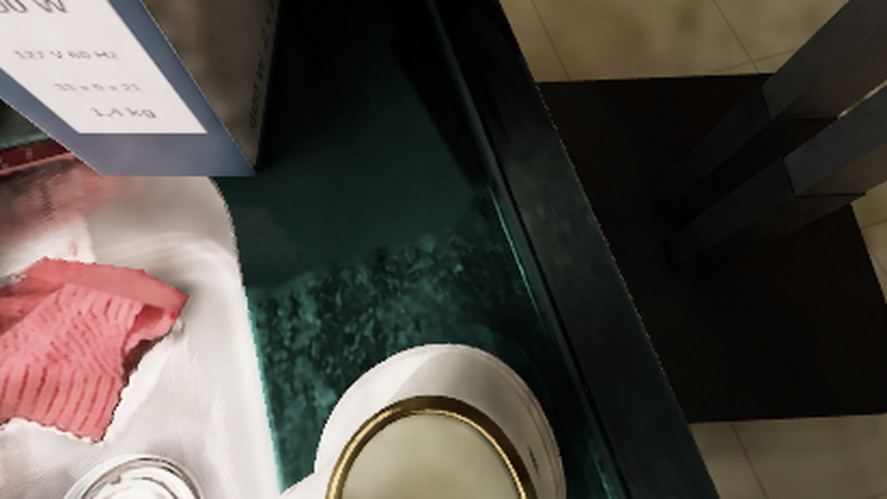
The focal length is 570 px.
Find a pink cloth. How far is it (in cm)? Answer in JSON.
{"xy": [87, 332], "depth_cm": 40.5}
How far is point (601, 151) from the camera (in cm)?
103.5
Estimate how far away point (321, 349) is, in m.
0.28
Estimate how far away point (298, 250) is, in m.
0.30
